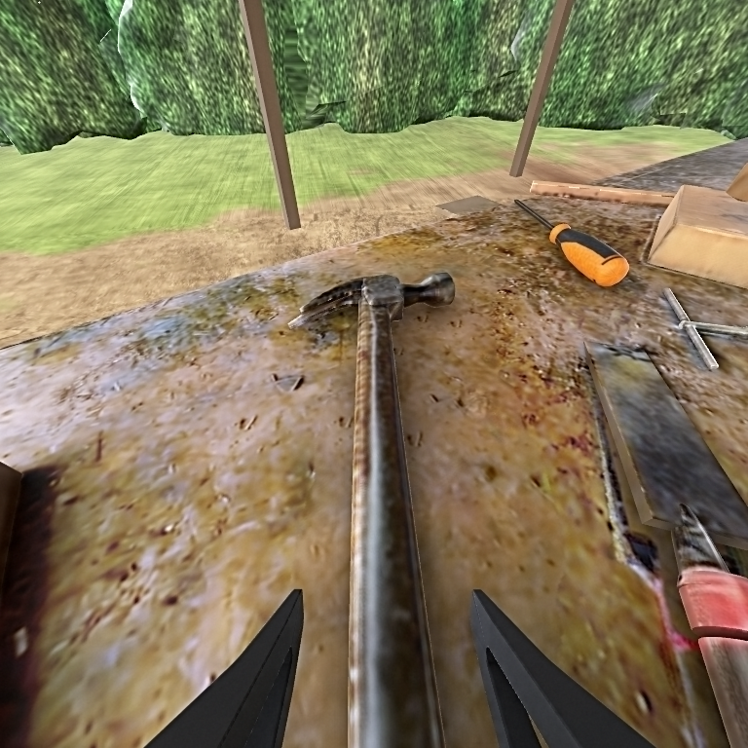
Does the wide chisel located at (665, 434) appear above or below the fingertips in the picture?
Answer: The wide chisel located at (665, 434) appears above the fingertips in the picture.
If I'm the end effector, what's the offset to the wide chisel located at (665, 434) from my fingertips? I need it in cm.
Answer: Go 16.0 cm to the right, 3.2 cm up and 7.3 cm forward.
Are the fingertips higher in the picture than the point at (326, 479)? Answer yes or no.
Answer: No.
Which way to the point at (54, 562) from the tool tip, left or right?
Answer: Left, as far as I can tell.
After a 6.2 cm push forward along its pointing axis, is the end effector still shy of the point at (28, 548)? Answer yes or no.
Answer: no
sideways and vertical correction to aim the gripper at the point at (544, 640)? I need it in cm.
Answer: I'd say 6.4 cm to the right and 2.9 cm down.
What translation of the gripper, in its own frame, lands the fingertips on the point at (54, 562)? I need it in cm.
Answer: The fingertips will meet the point at (54, 562) after a gripper-frame move of 15.3 cm to the left, 1.4 cm down and 3.3 cm forward.
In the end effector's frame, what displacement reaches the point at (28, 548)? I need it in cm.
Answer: The fingertips will meet the point at (28, 548) after a gripper-frame move of 16.9 cm to the left, 1.1 cm down and 3.7 cm forward.
